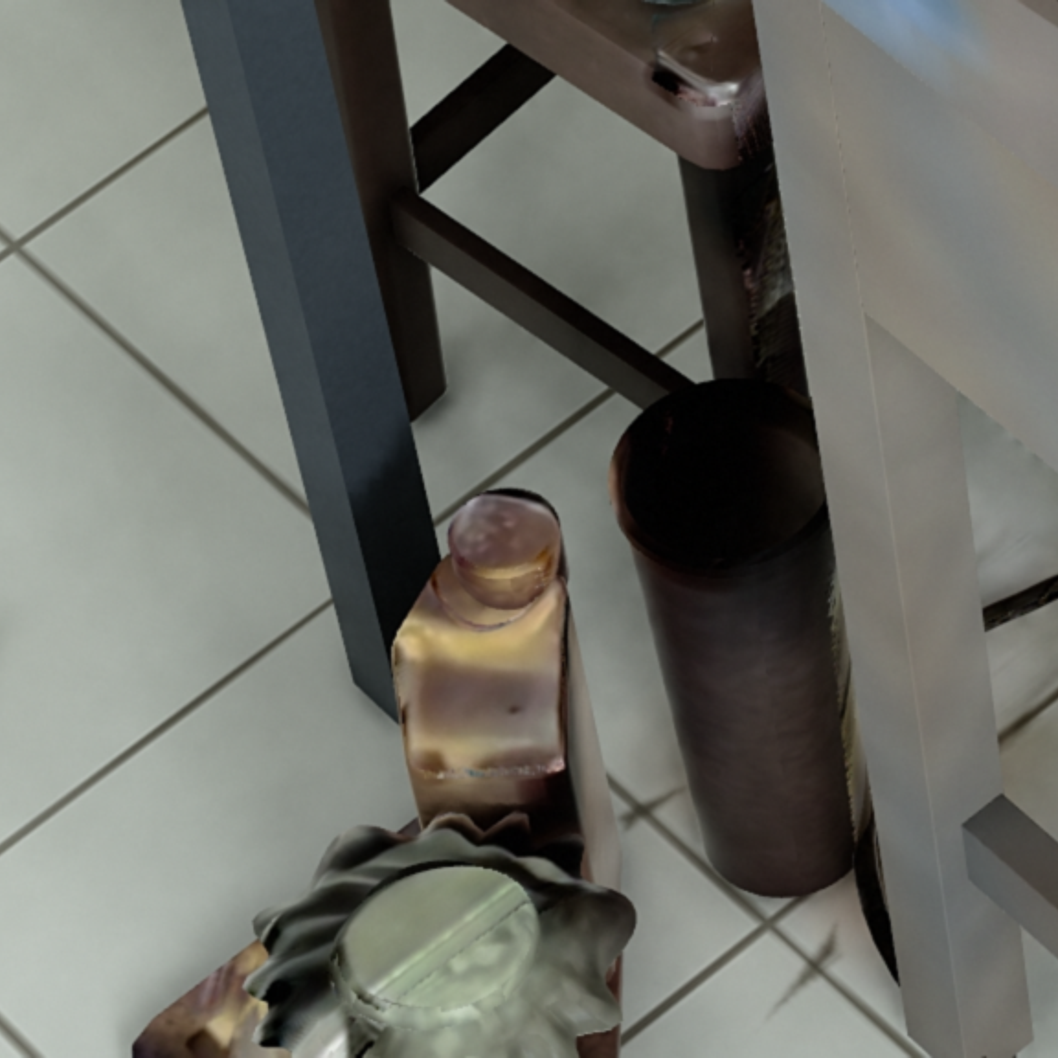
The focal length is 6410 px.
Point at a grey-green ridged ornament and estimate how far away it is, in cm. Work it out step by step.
Pixel: (368, 952)
Endpoints: (253, 931), (633, 931)
Size in the image = 633 − 253 = 380 px
Physical size ≈ 17.6 cm
Distance = focal length × physical size / size in the image = 6410 × 17.6 / 380 = 296.9 cm
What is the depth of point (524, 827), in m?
2.952
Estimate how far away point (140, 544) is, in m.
3.296
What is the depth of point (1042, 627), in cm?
320.1
